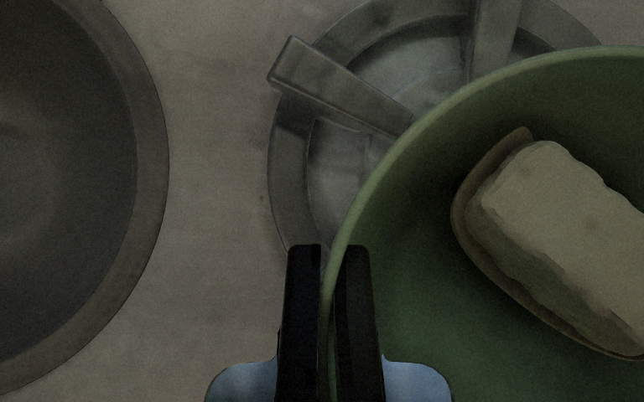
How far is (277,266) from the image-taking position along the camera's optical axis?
222 mm

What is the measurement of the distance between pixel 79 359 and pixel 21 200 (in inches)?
3.54

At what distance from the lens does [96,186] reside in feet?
0.86

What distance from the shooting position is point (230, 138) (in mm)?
222

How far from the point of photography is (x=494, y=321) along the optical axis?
166 mm

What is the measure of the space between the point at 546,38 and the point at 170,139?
0.13m

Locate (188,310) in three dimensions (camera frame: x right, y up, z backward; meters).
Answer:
(-0.046, -0.038, -0.220)

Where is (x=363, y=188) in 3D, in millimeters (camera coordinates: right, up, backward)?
(8, 2, -121)

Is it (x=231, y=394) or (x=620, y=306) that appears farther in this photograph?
(x=620, y=306)

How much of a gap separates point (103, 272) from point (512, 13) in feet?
0.55

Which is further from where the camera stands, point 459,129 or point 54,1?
point 54,1

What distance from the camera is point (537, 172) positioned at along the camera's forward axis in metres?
0.14

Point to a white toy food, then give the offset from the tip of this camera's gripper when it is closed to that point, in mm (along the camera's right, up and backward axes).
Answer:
[566,250], offset (51, 5, 2)

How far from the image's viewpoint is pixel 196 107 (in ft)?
0.73

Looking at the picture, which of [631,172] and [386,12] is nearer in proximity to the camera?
[631,172]

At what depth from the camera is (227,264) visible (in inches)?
8.70

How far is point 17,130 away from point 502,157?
8.39 inches

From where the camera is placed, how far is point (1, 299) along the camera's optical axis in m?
0.26
